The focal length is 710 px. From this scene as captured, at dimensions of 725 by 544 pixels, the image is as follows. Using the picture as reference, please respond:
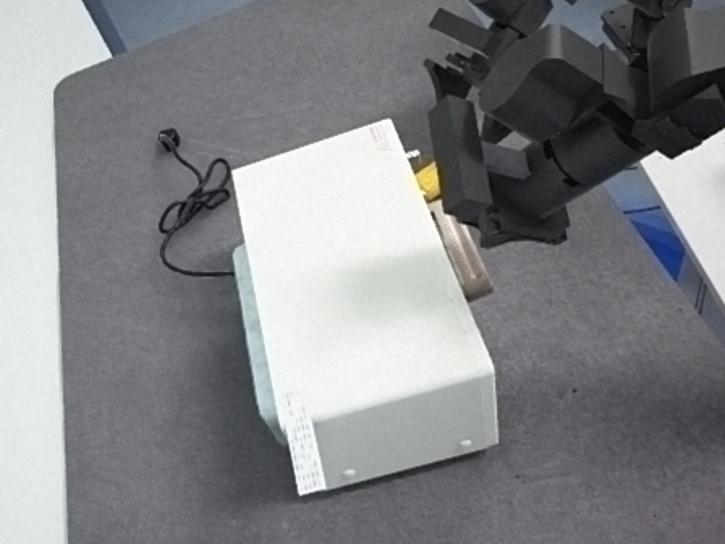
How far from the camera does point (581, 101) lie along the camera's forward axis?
0.507 metres

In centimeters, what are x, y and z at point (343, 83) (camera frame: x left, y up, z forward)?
(3.5, 32.3, 123.3)

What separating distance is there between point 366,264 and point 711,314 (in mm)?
832

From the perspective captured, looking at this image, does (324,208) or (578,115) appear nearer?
(578,115)

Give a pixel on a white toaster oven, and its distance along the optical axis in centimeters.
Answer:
[385, 391], 65.6 centimeters

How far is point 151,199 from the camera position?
3.788 ft

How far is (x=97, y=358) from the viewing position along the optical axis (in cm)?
98.3

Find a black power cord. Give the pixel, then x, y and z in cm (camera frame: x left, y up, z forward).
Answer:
(169, 135), at (33.5, 23.7, 119.9)

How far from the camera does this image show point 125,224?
1133mm

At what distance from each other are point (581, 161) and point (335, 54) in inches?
32.67

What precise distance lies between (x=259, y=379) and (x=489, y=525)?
0.947ft

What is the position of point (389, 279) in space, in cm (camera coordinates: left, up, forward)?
(-2.5, -0.8, 72.8)

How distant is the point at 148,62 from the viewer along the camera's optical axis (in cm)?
138.8

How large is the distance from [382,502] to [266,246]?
31.5cm

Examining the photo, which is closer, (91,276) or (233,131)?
(91,276)

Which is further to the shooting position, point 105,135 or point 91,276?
point 105,135

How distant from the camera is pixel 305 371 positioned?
0.681 m

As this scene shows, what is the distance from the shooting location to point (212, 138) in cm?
121.6

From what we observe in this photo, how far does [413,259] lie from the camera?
73.7 cm
